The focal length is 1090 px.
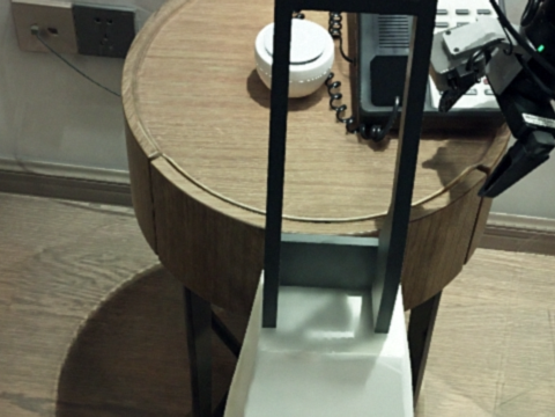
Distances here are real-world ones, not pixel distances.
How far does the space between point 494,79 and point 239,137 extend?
277 millimetres

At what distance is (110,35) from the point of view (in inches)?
58.80

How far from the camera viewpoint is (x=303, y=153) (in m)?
1.062

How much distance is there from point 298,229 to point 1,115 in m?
0.809

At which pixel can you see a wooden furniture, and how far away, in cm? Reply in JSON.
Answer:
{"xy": [207, 251], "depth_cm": 105.9}

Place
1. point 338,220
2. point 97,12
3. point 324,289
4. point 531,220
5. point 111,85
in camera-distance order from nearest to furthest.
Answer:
point 324,289, point 338,220, point 97,12, point 111,85, point 531,220

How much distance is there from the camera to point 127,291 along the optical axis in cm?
165.9

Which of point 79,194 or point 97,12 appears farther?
point 79,194

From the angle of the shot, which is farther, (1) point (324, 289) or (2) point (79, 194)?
(2) point (79, 194)

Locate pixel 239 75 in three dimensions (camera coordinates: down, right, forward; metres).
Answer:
(-0.137, -0.039, 1.132)

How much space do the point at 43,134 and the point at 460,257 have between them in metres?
0.792

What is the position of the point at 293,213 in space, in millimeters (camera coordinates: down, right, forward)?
(5, 14, 1012)

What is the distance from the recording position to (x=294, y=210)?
1015mm

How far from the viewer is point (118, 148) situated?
167.8cm

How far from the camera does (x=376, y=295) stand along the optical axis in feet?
2.414

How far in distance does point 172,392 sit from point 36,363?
20.4cm

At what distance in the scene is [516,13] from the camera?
54.88 inches

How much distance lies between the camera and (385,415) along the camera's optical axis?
0.741 metres
